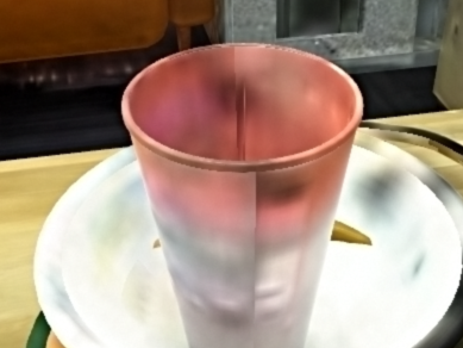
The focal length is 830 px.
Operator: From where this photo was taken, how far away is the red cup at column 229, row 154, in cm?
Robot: 34.0 centimetres
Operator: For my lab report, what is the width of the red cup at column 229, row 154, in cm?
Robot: 6.9 centimetres
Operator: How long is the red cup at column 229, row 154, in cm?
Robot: 11.9 centimetres
